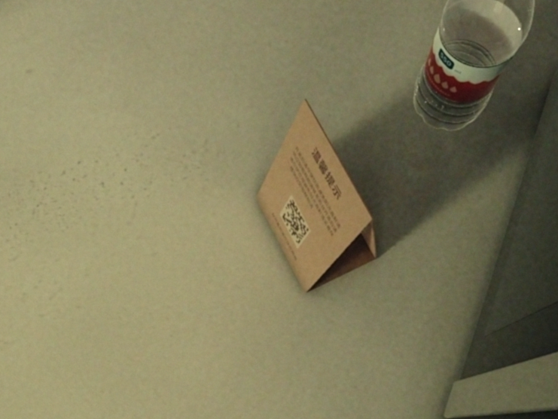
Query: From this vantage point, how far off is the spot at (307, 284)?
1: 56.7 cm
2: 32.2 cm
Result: 1: 56.7 cm
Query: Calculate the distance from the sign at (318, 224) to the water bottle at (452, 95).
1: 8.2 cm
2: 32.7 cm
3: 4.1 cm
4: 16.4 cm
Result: 4: 16.4 cm
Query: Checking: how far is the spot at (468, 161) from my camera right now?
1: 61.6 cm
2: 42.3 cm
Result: 1: 61.6 cm
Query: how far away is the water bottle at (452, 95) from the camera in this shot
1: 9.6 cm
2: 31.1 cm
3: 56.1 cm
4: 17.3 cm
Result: 3: 56.1 cm
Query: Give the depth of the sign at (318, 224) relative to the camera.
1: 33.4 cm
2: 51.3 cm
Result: 2: 51.3 cm
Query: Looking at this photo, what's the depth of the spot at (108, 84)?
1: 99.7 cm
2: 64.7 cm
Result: 2: 64.7 cm
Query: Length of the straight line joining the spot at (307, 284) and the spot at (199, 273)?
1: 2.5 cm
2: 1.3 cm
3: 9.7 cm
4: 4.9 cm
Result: 3: 9.7 cm
